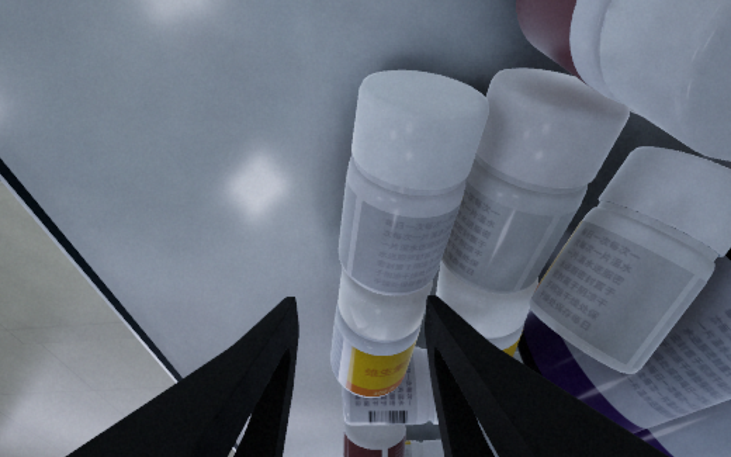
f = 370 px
**Question:** The point at <555, 200> and the small white bottle at <620, 297>: distance, in cm?
**Answer:** About 3.0 centimetres

**Question:** Please determine whether the point at <210, 245> is closer to the camera than the point at <439, 106>. (Y/N)
**Answer:** N

**Question:** Along the viewing direction, how far away is the point at <69, 366>, in cm?
**Answer:** About 155.1 centimetres

**Question:** how much deeper in the frame is the point at <10, 252> than the small white bottle at <620, 297>
I need it in cm.
**Answer:** About 102.2 centimetres

**Question:** what depth is the point at <212, 388> at
I need it in cm.
**Answer:** About 6.5 centimetres

